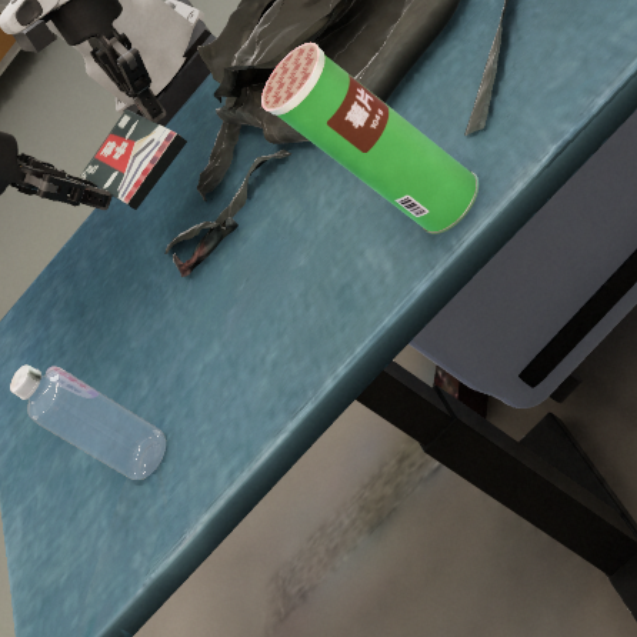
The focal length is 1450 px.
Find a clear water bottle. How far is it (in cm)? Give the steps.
Location: (116, 427)
Endpoints: (82, 449), (112, 400)
Size in the image = sqrt((112 - 82)^2 + (449 - 400)^2) = 57 px
Actual size: about 5.7 cm
Depth = focal length * actual size / size in the image = 1450 * 5.7 / 57 = 145.0 cm
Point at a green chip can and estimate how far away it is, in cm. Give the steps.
Location: (374, 124)
Endpoints: (359, 179), (406, 120)
Size in the image = sqrt((406 - 359)^2 + (179 - 120)^2) = 75 px
Actual size: about 6.5 cm
Depth = focal length * actual size / size in the image = 1450 * 6.5 / 75 = 125.7 cm
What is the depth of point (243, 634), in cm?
252.7
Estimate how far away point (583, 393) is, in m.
2.186
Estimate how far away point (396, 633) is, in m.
2.227
